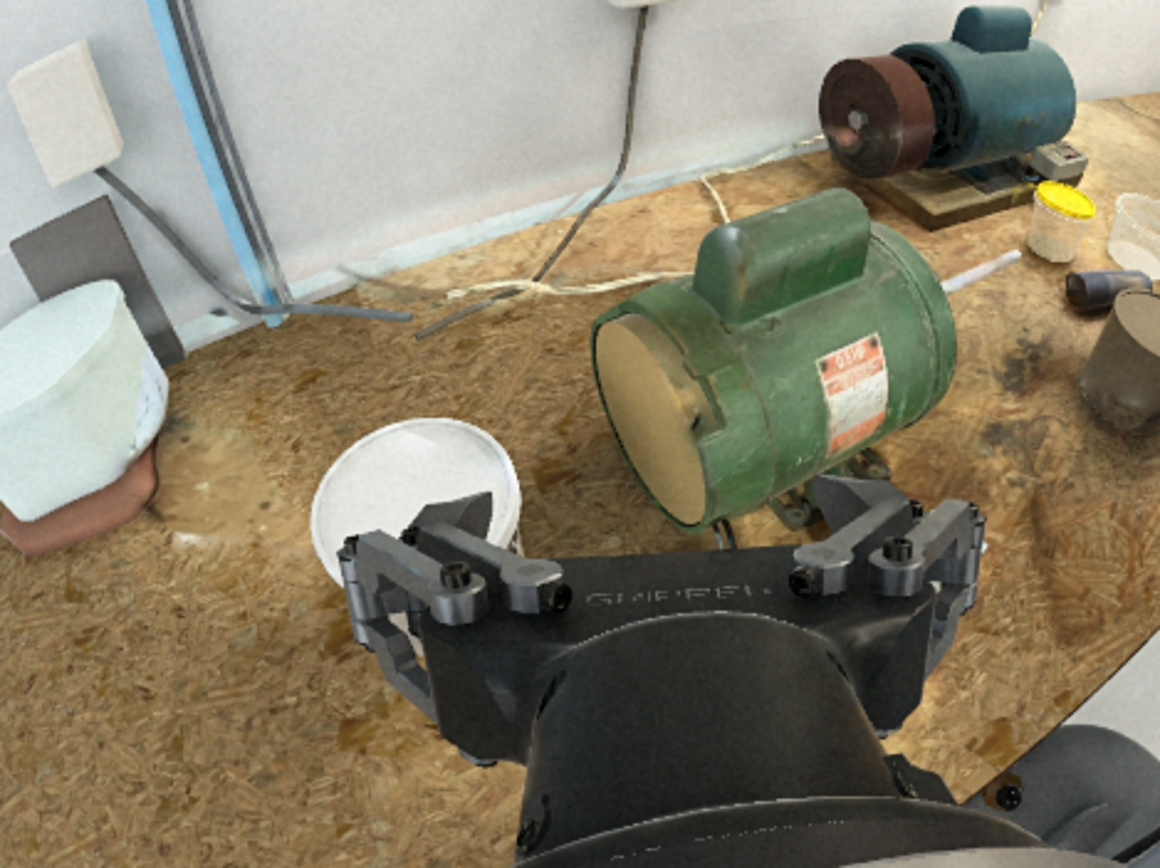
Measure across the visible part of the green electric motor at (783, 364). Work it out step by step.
Actual size ≈ 26.1 cm
Edge pixels: (626, 460), (935, 272)
Size in pixels = sqrt((935 - 626)^2 + (460 - 272)^2) = 362 px
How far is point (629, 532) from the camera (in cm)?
52.5
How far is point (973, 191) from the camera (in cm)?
81.3
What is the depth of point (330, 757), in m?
0.41
